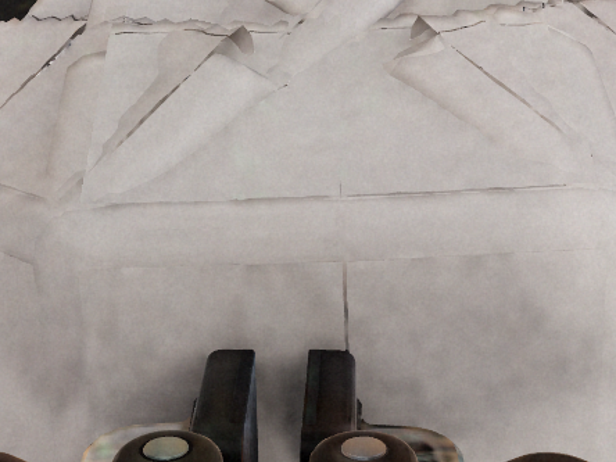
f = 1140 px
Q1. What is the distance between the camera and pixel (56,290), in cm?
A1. 15.4 cm.

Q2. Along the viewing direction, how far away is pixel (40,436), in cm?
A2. I'd say 16.6 cm.

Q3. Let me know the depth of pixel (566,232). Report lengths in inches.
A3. Roughly 6.0 in from the viewpoint.

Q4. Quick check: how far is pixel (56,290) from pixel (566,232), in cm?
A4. Close to 6.9 cm.

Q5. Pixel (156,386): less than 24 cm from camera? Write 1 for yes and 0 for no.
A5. 1

